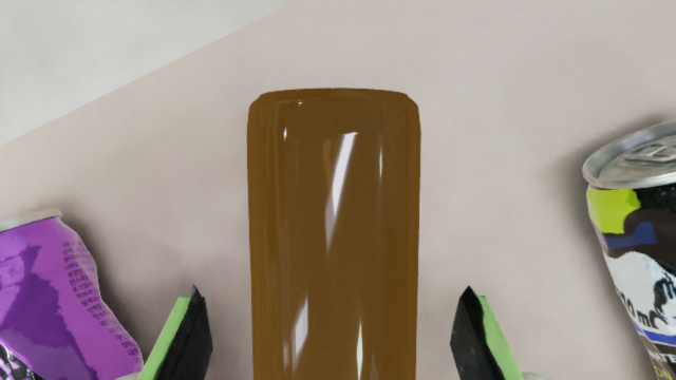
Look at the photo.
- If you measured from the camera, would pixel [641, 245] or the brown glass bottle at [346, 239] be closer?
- The closer one is the brown glass bottle at [346, 239].
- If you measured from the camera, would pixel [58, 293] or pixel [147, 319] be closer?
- The closer one is pixel [58, 293].
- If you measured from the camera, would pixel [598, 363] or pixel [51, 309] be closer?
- The closer one is pixel [51, 309].
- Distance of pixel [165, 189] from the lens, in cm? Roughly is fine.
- Around 16 centimetres.
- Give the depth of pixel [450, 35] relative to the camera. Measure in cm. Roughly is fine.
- It's 15 centimetres away.
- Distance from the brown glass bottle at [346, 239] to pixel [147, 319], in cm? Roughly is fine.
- ~11 centimetres
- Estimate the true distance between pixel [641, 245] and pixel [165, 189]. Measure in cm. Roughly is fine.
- It comes to 17 centimetres.
